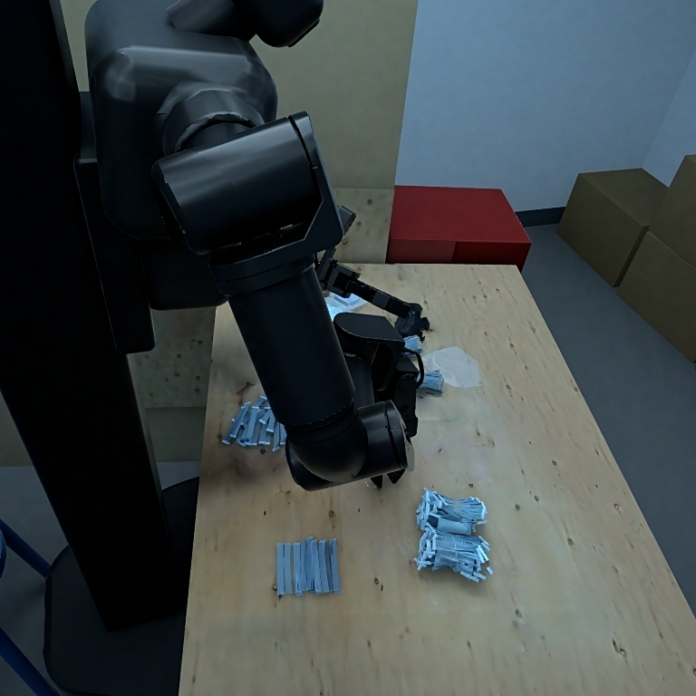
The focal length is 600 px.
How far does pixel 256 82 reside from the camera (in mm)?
575

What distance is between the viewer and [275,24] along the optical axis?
1.901 feet

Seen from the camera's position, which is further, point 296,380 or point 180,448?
point 180,448

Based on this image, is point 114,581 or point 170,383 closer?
point 114,581

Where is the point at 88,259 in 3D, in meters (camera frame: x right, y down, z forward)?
(-0.299, -0.102, 0.690)

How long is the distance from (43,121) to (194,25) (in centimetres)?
17.6

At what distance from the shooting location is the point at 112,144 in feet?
1.86

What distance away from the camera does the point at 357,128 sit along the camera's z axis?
139.7 cm

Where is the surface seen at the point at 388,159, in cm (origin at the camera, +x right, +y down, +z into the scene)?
(9.7, -45.4, 144.9)

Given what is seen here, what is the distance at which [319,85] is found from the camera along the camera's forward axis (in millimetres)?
1332

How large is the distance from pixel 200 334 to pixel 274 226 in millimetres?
1218

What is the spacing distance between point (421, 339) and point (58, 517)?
31.92 inches

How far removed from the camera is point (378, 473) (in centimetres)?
64.5

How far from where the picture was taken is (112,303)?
28.24 inches

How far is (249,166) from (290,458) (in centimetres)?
30.6

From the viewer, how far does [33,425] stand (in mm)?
836

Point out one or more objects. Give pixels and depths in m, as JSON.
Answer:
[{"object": "translucent plastic sheet", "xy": [467, 372], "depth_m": 1.311}]
